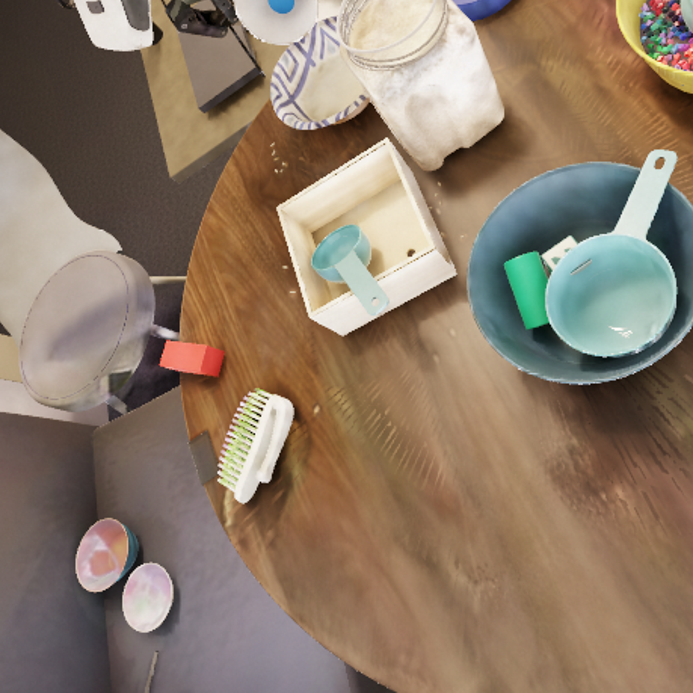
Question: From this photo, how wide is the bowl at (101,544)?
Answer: 7 inches

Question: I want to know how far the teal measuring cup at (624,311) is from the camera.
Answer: 17 inches

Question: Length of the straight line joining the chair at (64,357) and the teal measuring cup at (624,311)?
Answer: 68 inches

